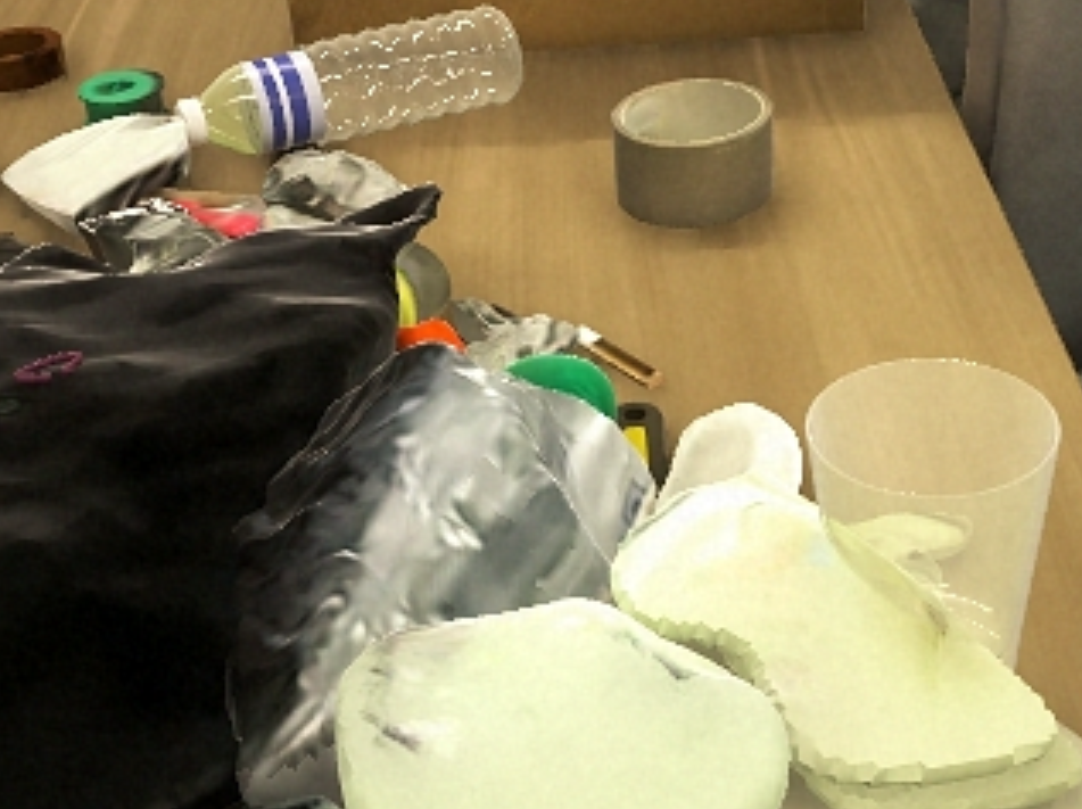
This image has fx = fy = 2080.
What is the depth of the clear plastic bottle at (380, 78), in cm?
116.6
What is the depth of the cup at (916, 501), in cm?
71.4
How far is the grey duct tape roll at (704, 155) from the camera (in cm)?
110.6
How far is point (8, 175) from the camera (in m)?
1.141
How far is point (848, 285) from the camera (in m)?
1.029
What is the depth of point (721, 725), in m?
0.630
